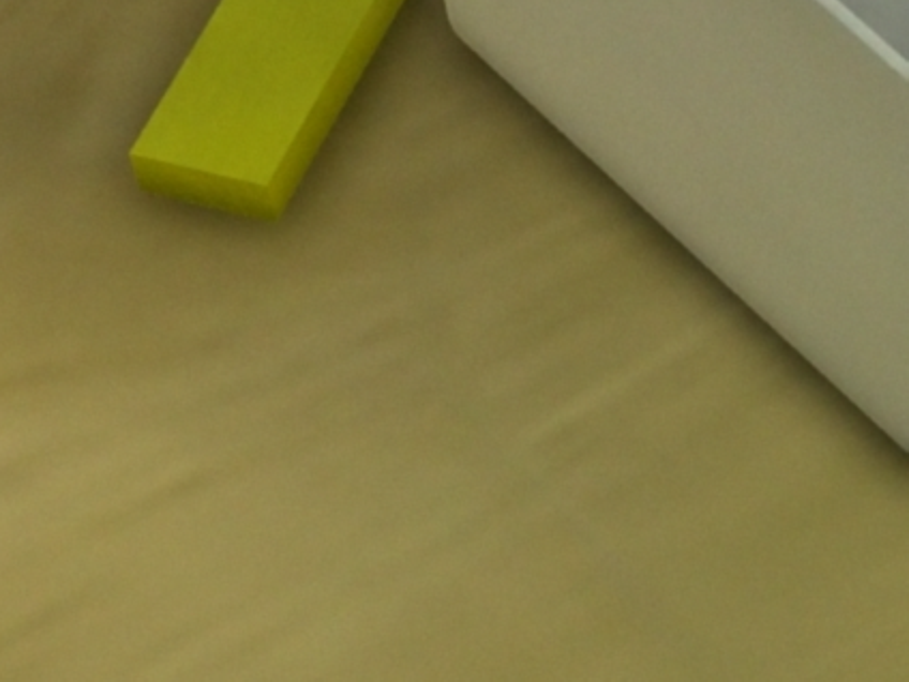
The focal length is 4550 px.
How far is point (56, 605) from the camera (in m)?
0.550
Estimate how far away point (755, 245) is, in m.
0.547
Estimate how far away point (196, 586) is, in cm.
54.9
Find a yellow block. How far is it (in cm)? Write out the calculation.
Location: (303, 78)
Opposite edges: (205, 27), (342, 106)
Size in pixels = √((342 − 205)² + (106 − 27)²) = 158 px
Actual size ≈ 2.1 cm
Distance = focal length × actual size / size in pixels = 4550 × 2.1 / 158 = 60.5 cm
